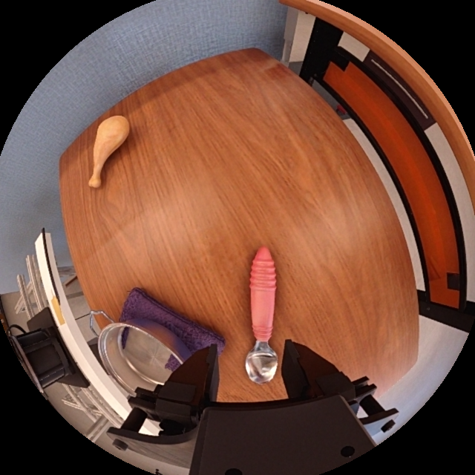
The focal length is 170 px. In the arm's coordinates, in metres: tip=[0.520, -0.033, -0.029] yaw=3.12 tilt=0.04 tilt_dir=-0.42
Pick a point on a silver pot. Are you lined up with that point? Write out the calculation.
Silver pot: pixel (144, 352)
Spot straight below the gripper: (248, 318)
Error right in the picture ≈ -0.101 m
Error up in the picture ≈ -0.042 m
Picture right, in the arm's axes = (cos(yaw), sin(yaw)) = (cos(3.12), sin(3.12)) = (-1.000, 0.022)
Picture up, in the arm's axes = (-sin(yaw), cos(yaw)) = (-0.022, -1.000)
Move = error right × picture right + error up × picture up = -0.101 × (-1.000, 0.022) + (-0.042) × (-0.022, -1.000) = (0.102, 0.040) m
Target = tip + move = (0.520, -0.033) + (0.102, 0.040) = (0.622, 0.007) m
Length of the move = √(0.102² + 0.040²) = 0.110 m
Lined up (within 0.02 m)? 0.110 ≥ 0.02, so no
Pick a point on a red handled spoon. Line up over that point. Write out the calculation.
Red handled spoon: pixel (264, 372)
Spot straight below the gripper: (248, 318)
Error right in the picture ≈ 0.017 m
Error up in the picture ≈ -0.060 m
Picture right, in the arm's axes = (cos(yaw), sin(yaw)) = (cos(3.12), sin(3.12)) = (-1.000, 0.022)
Picture up, in the arm's axes = (-sin(yaw), cos(yaw)) = (-0.022, -1.000)
Move = error right × picture right + error up × picture up = 0.017 × (-1.000, 0.022) + (-0.060) × (-0.022, -1.000) = (-0.016, 0.060) m
Target = tip + move = (0.520, -0.033) + (-0.016, 0.060) = (0.504, 0.027) m
Length of the move = √((-0.016)² + 0.060²) = 0.062 m
Lined up before the move (within 0.02 m)? 0.062 ≥ 0.02, so no
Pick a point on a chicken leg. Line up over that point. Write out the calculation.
Chicken leg: pixel (110, 136)
Spot straight below the gripper: (248, 318)
Error right in the picture ≈ -0.145 m
Error up in the picture ≈ 0.178 m
Picture right, in the arm's axes = (cos(yaw), sin(yaw)) = (cos(3.12), sin(3.12)) = (-1.000, 0.022)
Picture up, in the arm's axes = (-sin(yaw), cos(yaw)) = (-0.022, -1.000)
Move = error right × picture right + error up × picture up = -0.145 × (-1.000, 0.022) + 0.178 × (-0.022, -1.000) = (0.141, -0.181) m
Target = tip + move = (0.520, -0.033) + (0.141, -0.181) = (0.661, -0.214) m
Length of the move = √(0.141² + (-0.181)²) = 0.229 m
Lined up before the move (within 0.02 m)? 0.229 ≥ 0.02, so no
